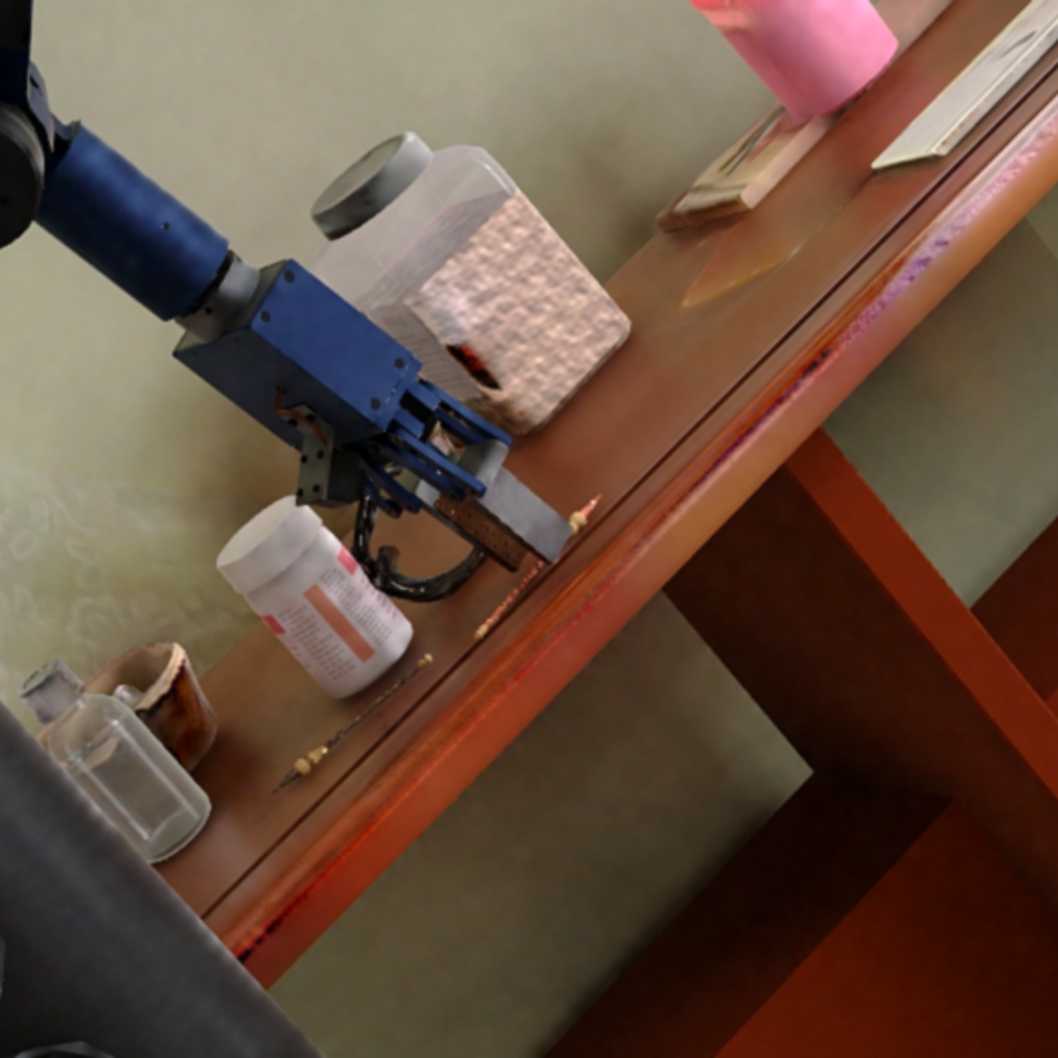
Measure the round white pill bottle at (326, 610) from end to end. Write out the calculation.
Real size ≈ 7.1 cm
Edge pixels: (287, 565), (381, 674)
Apparent size = sqrt((381 - 287)^2 + (674 - 565)^2) = 144 px
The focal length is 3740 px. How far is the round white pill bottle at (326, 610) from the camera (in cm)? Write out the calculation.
Distance = focal length * real size / apparent size = 3740 * 7.1 / 144 = 184.4 cm
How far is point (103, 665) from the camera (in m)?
2.057
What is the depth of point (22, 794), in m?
1.101
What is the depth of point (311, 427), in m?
1.712
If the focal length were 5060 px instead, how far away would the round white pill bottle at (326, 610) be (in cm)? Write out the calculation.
Distance = focal length * real size / apparent size = 5060 * 7.1 / 144 = 249.5 cm
